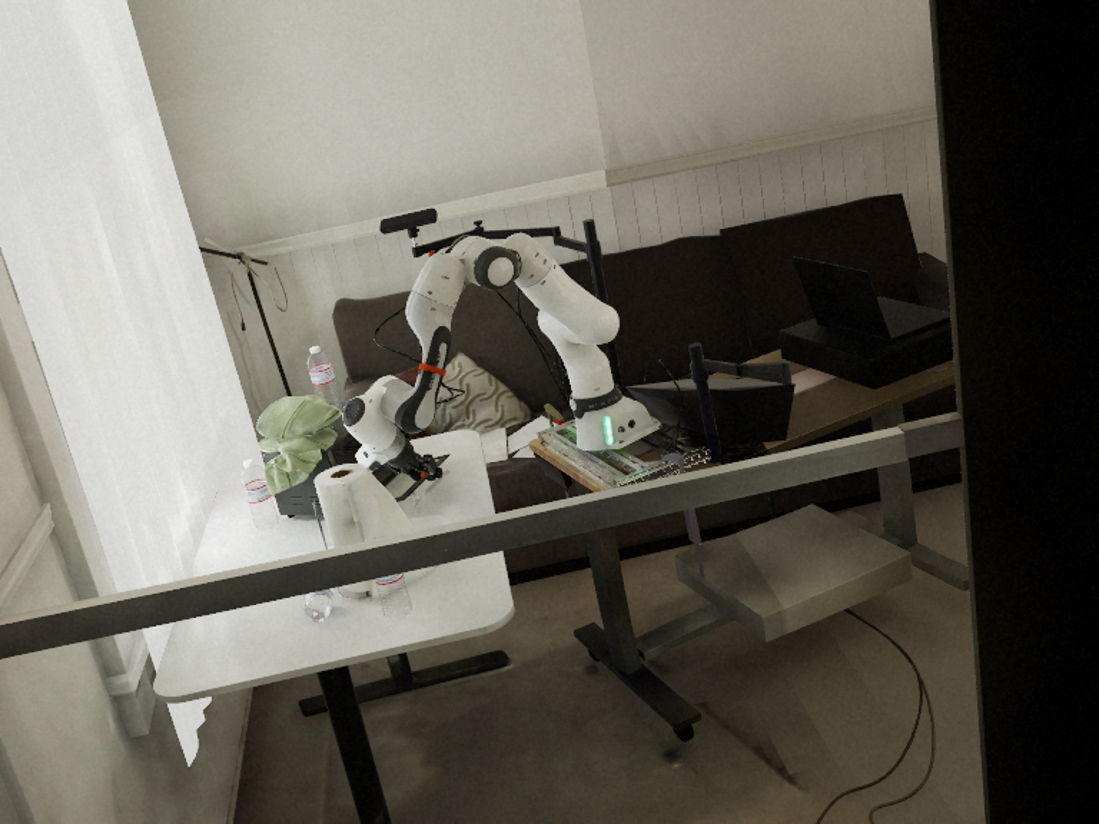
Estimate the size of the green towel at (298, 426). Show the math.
True span ≈ 24.4 cm
Edges: (264, 472), (320, 397)
Apparent span = √((320 − 264)² + (472 − 397)²) = 94 px
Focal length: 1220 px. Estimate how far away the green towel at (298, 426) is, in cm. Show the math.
Depth = focal length × true span / apparent span = 1220 × 24.4 / 94 = 316.7 cm
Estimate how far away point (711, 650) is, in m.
3.682
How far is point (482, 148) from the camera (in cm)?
470.5
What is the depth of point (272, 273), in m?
4.769
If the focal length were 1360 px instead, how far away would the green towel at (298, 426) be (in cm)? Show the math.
Depth = focal length × true span / apparent span = 1360 × 24.4 / 94 = 353.0 cm
